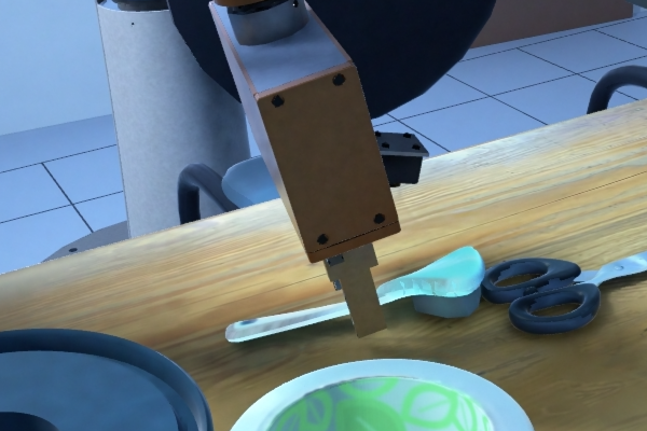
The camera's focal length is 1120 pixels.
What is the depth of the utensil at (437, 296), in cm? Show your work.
Physical span ≈ 3.1 cm
Edge pixels: (424, 267), (447, 317)
Apparent span = sqrt((447 - 424)^2 + (317 - 267)^2) = 55 px
Distance from the camera = focal length * physical span / apparent span = 1120 * 3.1 / 55 = 63.1 cm
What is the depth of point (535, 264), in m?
0.64
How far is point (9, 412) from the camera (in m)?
0.40
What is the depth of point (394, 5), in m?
1.26
